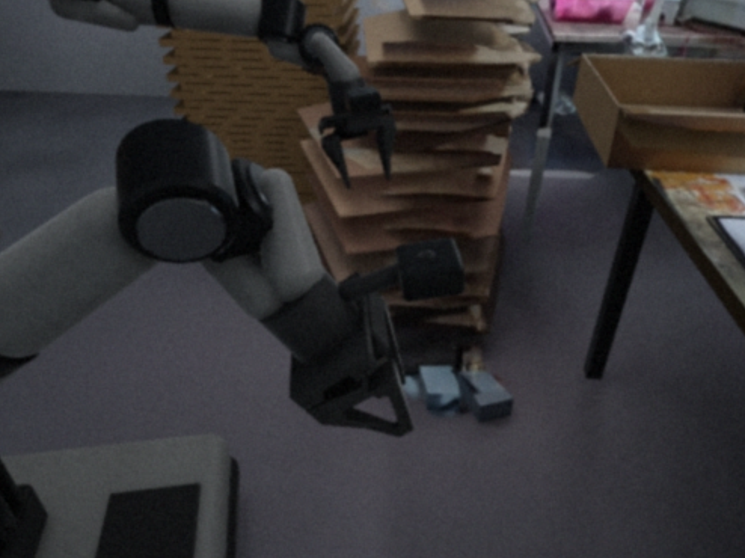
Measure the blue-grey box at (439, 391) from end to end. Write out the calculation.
Actual size ≈ 11.0 cm
Edge pixels: (439, 366), (439, 410)
Size in pixels = 410 - 366 = 44 px
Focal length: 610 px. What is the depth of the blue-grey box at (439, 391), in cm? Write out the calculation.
Depth = focal length × actual size / size in pixels = 610 × 11.0 / 44 = 152.5 cm
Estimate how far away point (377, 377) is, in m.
0.419
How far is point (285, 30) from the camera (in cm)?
83.0
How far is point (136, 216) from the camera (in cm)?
32.1
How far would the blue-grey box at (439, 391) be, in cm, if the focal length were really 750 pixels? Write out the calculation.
Depth = focal length × actual size / size in pixels = 750 × 11.0 / 44 = 187.5 cm
